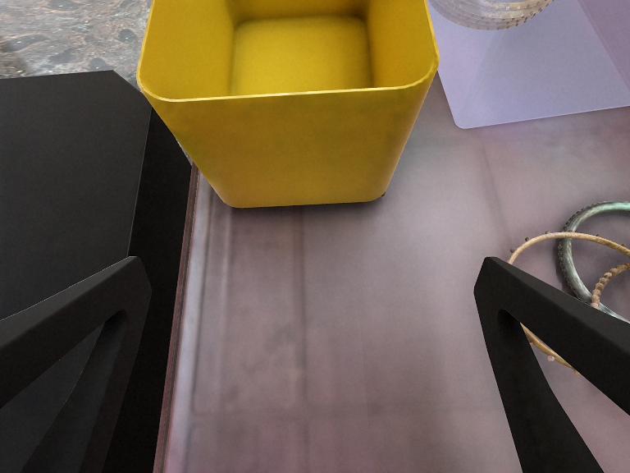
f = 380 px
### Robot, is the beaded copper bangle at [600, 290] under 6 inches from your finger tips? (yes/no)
Yes

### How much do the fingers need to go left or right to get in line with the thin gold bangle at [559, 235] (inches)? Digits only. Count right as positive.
3.7

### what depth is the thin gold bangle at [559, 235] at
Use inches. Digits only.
5.7

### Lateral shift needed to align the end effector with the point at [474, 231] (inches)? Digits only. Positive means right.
2.6

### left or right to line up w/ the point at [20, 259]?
left

